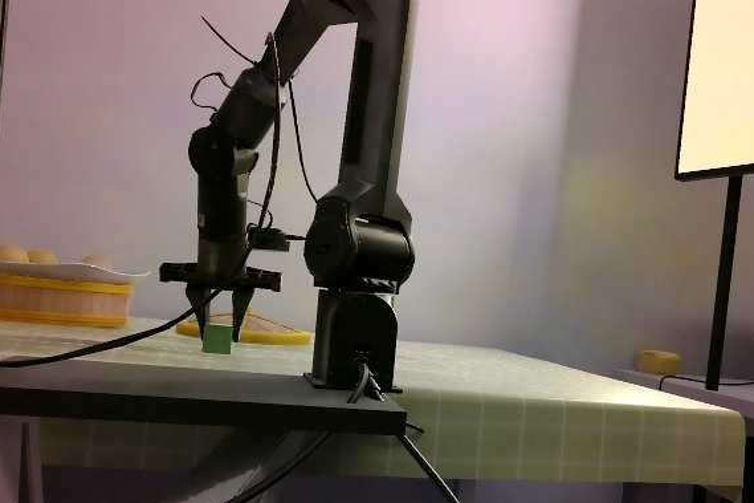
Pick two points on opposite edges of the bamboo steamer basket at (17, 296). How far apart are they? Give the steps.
Real size ≈ 6.6 cm
Opposite edges: (55, 324), (59, 280)
Apparent size = √((59 − 55)² + (324 − 280)²) = 44 px
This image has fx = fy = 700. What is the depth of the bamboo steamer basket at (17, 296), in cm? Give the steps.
Depth = focal length × real size / apparent size = 700 × 6.6 / 44 = 105.0 cm
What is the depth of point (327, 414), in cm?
51.0
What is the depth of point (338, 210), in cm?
61.1
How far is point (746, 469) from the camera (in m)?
1.639
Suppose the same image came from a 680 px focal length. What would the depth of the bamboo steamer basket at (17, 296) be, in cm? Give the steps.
Depth = focal length × real size / apparent size = 680 × 6.6 / 44 = 102.0 cm
